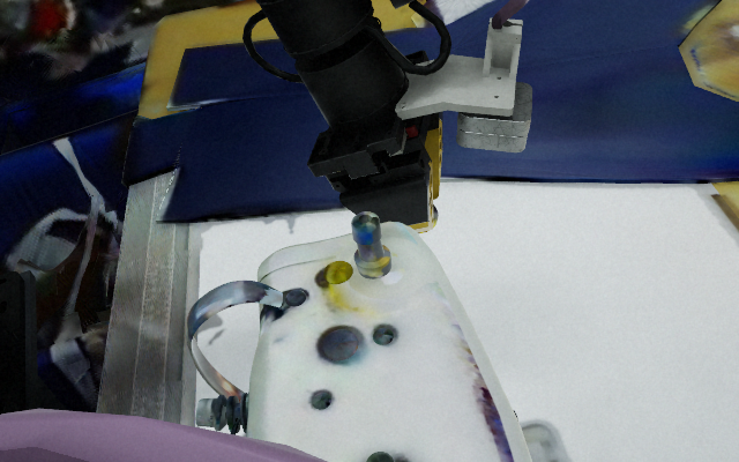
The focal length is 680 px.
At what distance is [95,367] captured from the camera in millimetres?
811

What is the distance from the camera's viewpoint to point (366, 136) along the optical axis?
1.363ft

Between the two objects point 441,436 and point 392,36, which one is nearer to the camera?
point 441,436

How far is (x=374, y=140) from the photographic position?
0.408 m

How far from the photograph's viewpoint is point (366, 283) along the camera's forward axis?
0.298 meters

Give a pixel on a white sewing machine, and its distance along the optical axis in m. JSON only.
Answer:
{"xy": [355, 343], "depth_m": 0.276}

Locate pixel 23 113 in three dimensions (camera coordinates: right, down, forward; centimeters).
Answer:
(-79.0, -26.8, 156.2)

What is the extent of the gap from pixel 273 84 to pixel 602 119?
0.389m

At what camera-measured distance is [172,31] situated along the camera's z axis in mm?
981

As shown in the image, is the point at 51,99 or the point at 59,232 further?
the point at 51,99

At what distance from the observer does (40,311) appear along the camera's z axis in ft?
3.548

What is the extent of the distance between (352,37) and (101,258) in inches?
29.96

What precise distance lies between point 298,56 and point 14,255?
98.4 cm

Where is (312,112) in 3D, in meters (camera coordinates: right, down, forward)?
(-0.066, -0.137, 0.793)

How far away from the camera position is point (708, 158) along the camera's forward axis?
0.666m

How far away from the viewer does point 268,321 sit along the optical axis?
11.60 inches

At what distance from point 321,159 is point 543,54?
1.634ft

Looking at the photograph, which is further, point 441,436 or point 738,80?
point 738,80
